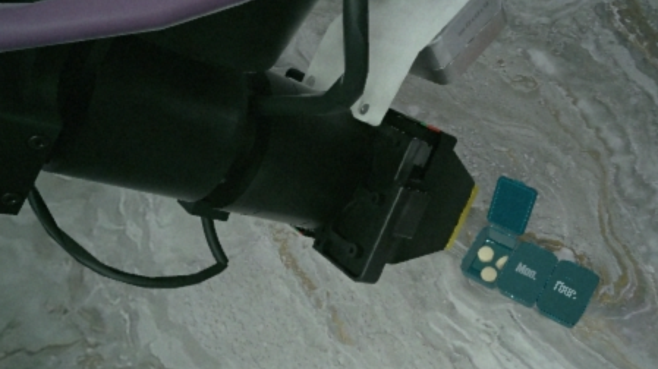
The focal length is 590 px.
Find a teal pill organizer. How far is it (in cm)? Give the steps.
Position in the image: (566, 296)
Endpoints: (485, 225), (599, 282)
Size in pixels = √((599 - 485)² + (282 - 225)²) = 127 px
True size ≈ 8.4 cm
Distance from the camera = focal length · true size / size in pixels = 590 · 8.4 / 127 = 39.0 cm
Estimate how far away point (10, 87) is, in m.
0.151
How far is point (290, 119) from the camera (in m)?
0.207
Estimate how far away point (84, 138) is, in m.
0.165
